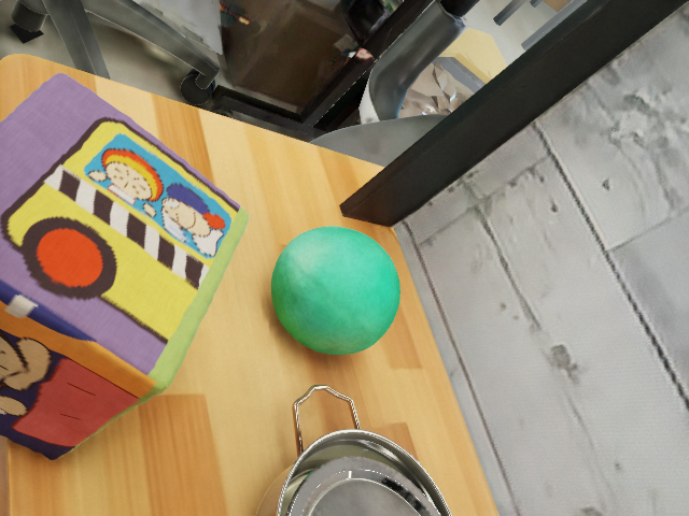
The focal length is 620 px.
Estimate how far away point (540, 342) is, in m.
0.339
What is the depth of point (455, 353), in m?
0.379
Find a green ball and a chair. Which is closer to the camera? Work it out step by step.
Green ball: pixel (346, 288), depth ≈ 27.3 cm
Chair: pixel (70, 29), depth ≈ 93.7 cm
Comparison: 27.3 < 93.7
Closer to the camera: green ball
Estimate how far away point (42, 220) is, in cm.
16.1
